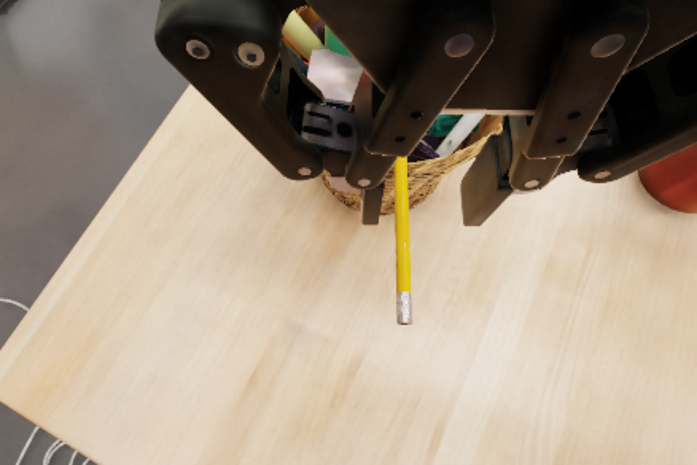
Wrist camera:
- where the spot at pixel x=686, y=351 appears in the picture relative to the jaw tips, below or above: below
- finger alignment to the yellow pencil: 2 mm left and 18 mm up
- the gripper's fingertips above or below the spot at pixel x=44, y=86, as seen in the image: below
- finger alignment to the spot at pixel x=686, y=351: 239 mm right and 51 mm down
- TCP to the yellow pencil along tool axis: 36 mm
